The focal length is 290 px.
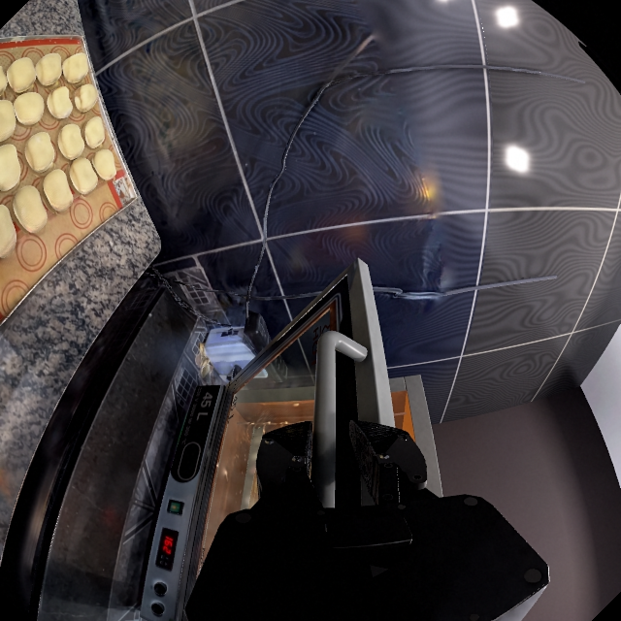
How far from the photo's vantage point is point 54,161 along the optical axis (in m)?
0.251

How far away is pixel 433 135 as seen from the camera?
39.4cm

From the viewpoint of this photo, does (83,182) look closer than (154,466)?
Yes

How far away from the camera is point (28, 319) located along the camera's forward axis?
0.746 ft

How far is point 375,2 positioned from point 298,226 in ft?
1.425

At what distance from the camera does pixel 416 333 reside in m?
0.698

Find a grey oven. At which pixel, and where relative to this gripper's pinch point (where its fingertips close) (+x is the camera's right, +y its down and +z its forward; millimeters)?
(169,577), offset (-238, 338, 78)

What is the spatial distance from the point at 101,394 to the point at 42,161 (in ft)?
1.164

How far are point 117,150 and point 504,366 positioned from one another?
115.9cm

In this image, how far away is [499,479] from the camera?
784 millimetres

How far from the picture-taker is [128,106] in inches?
14.14

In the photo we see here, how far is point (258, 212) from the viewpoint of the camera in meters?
0.512

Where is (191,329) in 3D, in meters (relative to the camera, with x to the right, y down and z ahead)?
(-0.285, 0.045, 0.651)

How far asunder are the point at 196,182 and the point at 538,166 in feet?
2.182

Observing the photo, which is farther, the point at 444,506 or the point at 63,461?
the point at 63,461

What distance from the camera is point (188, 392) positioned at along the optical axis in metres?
0.595

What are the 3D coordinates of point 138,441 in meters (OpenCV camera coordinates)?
(-0.302, 0.230, 0.407)

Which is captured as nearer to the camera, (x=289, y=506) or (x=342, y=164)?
(x=289, y=506)
